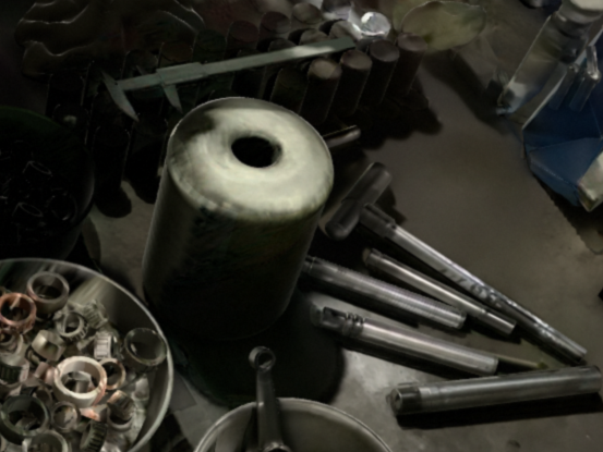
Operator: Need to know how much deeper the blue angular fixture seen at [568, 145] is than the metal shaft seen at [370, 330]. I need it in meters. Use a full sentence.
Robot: The blue angular fixture seen at [568, 145] is farther from the camera than the metal shaft seen at [370, 330] by 0.25 m.
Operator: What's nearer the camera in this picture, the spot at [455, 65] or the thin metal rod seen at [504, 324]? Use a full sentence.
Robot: Between the spot at [455, 65] and the thin metal rod seen at [504, 324], the one closer to the camera is the thin metal rod seen at [504, 324].
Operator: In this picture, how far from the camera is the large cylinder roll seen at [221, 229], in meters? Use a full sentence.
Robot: From where the picture was taken, the large cylinder roll seen at [221, 229] is about 1.26 m away.
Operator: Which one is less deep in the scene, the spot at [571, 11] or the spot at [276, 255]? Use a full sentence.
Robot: Of the spot at [571, 11] and the spot at [276, 255], the one in front from the camera's view is the spot at [276, 255].
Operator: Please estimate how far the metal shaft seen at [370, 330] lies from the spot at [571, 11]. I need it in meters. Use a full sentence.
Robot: The 3D distance between the metal shaft seen at [370, 330] and the spot at [571, 11] comes to 0.52 m.
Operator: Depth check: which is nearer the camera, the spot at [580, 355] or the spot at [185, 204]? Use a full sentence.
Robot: In the depth comparison of the spot at [580, 355] and the spot at [185, 204], the closer one is the spot at [185, 204].
